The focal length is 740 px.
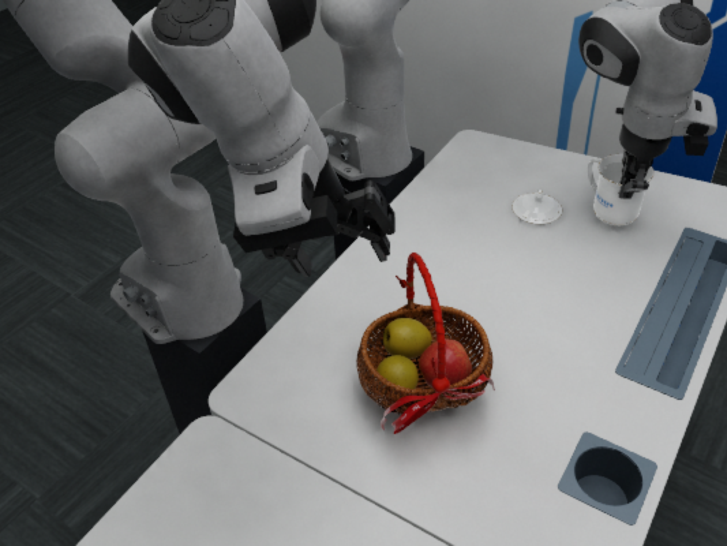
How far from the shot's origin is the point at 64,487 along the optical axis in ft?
5.926

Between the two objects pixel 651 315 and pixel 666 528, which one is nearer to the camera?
pixel 651 315

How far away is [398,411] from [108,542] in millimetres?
392

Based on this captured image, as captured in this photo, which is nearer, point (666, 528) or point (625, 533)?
point (625, 533)

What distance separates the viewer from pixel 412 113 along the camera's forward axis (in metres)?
2.035

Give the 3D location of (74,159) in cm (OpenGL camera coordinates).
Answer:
(-33.9, 13.4, -86.8)

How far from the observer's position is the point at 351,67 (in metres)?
1.294

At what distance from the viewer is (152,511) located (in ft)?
3.058

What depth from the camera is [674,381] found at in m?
1.101

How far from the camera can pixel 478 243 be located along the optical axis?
1277 mm

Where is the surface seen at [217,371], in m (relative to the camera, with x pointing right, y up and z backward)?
(-0.233, -0.158, -1.181)

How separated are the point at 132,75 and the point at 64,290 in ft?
5.071

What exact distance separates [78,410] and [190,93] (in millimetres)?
1606

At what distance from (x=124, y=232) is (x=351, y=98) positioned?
4.613 ft

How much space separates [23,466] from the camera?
1.855 meters

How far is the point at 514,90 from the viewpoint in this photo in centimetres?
179.2

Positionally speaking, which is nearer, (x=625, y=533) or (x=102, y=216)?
(x=625, y=533)
